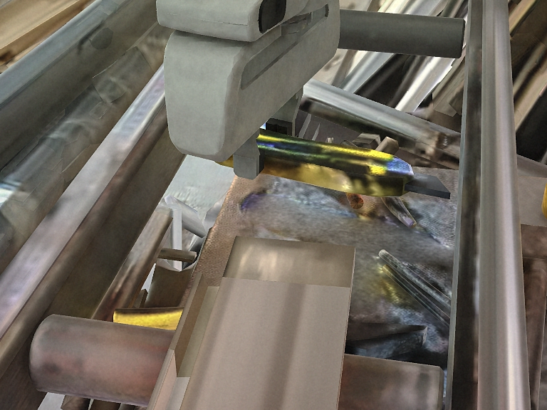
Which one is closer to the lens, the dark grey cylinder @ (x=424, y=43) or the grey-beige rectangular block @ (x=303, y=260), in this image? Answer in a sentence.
It's the grey-beige rectangular block.

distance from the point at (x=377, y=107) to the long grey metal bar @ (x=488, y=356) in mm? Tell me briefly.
Close to 1006 millimeters.

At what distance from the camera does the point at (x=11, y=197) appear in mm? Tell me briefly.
Around 1580 millimeters.

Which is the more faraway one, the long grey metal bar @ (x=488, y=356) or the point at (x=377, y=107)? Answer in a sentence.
The point at (x=377, y=107) lies farther out.

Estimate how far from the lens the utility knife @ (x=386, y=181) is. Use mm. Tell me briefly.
Around 589 millimeters.

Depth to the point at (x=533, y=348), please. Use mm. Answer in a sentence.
I'd estimate 505 millimeters.

